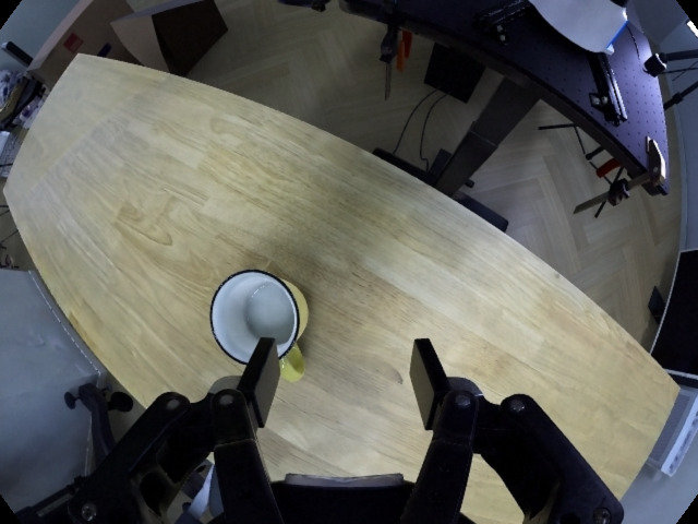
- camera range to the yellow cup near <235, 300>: 30.9 cm
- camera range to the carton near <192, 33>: 100.6 cm
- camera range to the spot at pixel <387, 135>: 109.7 cm
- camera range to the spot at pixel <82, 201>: 38.4 cm
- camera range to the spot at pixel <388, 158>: 105.1 cm
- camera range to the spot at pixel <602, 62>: 26.7 cm
